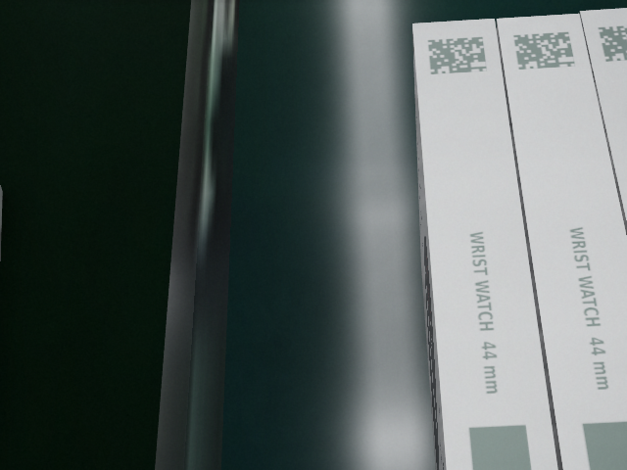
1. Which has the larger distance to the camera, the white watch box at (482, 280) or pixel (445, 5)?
pixel (445, 5)
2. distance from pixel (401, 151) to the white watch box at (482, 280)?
roughly 0.187 meters
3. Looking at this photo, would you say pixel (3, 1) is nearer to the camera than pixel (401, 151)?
no
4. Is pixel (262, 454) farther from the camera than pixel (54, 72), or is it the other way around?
pixel (54, 72)
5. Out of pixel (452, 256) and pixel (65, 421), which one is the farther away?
pixel (65, 421)
